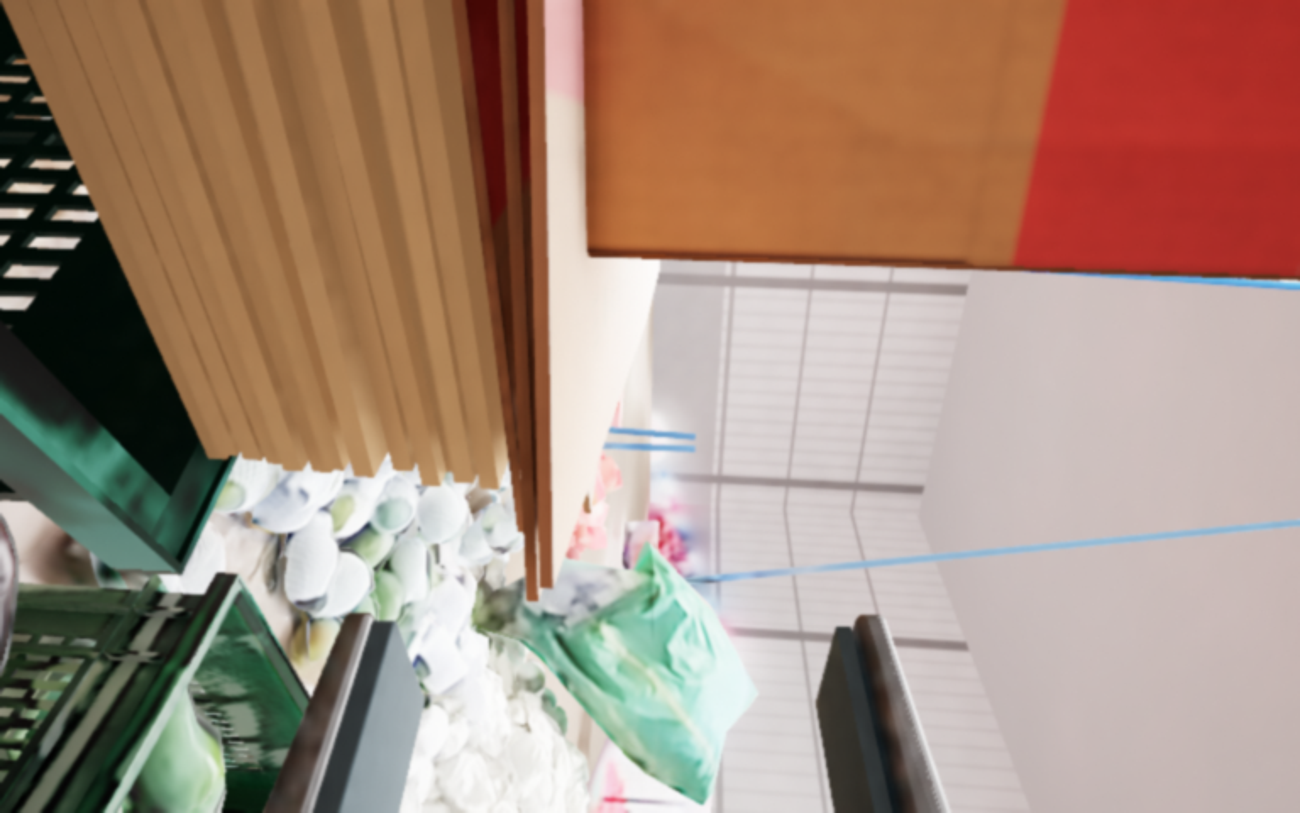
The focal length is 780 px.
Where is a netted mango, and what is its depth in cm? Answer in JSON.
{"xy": [310, 583], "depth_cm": 150.4}
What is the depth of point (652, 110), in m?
0.189
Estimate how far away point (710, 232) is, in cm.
19.9
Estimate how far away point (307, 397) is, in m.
0.269
